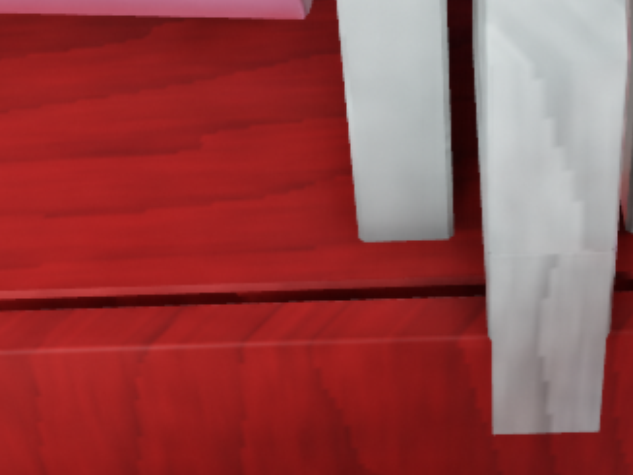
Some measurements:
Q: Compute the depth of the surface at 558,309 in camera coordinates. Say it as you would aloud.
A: seven centimetres
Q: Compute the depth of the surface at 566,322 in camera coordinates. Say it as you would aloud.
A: seven centimetres
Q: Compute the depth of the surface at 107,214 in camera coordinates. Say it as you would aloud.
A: eight centimetres
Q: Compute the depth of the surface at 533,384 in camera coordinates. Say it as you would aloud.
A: seven centimetres
